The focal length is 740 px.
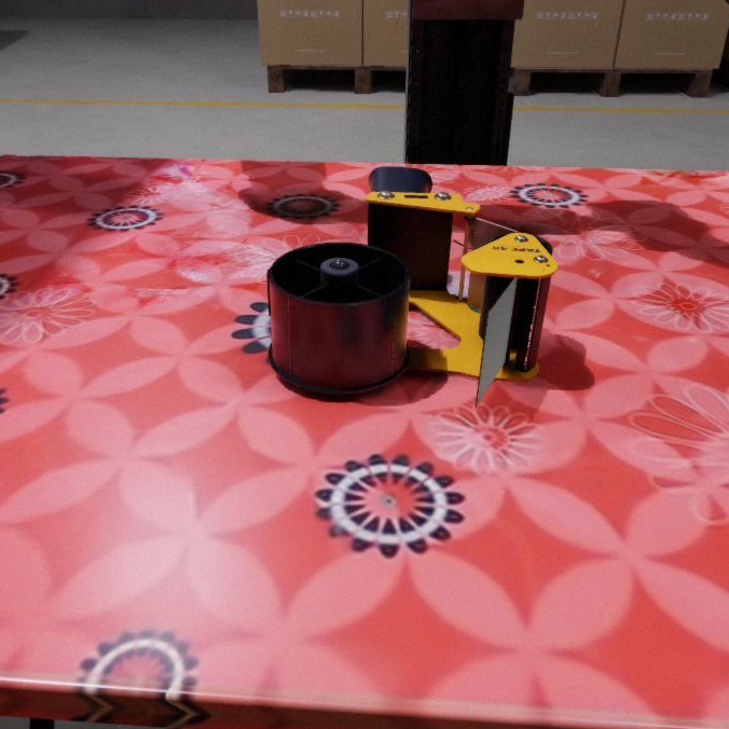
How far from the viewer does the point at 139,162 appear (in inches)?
29.86

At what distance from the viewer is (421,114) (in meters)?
1.067

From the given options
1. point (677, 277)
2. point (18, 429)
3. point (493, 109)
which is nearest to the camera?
point (18, 429)

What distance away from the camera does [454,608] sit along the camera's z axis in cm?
27.1

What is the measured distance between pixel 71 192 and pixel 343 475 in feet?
1.556

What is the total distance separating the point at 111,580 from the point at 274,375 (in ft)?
0.507

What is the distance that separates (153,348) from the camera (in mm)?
432

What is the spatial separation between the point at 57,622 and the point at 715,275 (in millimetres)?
468

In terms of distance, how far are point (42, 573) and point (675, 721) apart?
0.230 meters

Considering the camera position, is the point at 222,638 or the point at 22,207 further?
the point at 22,207

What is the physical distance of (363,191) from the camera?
0.681m

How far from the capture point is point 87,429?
364 millimetres

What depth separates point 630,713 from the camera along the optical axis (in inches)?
9.27

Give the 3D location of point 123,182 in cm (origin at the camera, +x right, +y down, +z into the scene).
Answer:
(-22.8, -17.2, 70.0)

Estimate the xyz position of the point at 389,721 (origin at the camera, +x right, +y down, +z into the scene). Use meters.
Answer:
(0.008, 0.115, 0.239)

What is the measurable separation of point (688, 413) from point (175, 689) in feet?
0.909

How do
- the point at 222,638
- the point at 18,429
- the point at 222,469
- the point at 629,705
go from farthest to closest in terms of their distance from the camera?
the point at 18,429
the point at 222,469
the point at 222,638
the point at 629,705

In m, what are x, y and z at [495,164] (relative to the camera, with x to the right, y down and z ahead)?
(0.190, -0.290, 1.074)

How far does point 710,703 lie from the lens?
239 mm

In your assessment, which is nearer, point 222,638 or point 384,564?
point 222,638

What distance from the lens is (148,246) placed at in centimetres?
56.6

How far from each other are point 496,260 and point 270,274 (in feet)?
0.383

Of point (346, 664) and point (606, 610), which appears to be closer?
point (346, 664)
